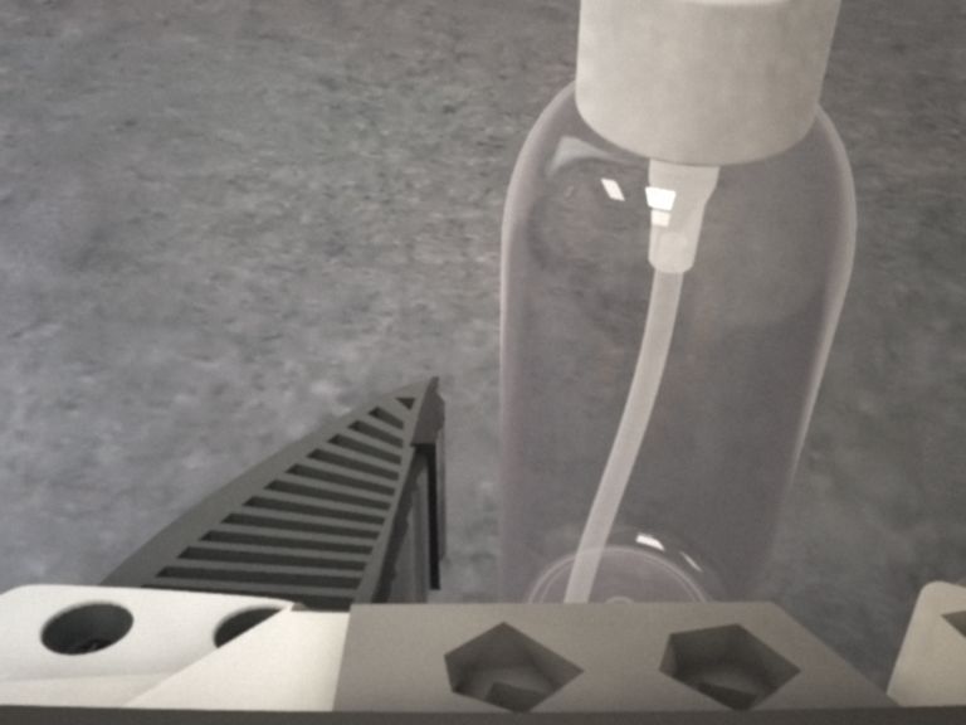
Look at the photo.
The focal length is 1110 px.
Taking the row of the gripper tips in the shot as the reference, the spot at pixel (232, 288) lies above it.
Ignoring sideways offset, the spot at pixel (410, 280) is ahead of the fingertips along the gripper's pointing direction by 10.9 centimeters.
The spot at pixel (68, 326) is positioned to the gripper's left.
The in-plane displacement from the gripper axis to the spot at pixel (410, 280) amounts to 2.5 centimeters to the left and 2.4 centimeters down.
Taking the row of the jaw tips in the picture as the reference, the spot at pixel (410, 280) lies above it.
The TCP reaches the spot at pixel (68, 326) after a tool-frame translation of 9.4 centimeters to the left, 2.9 centimeters down and 9.6 centimeters forward.
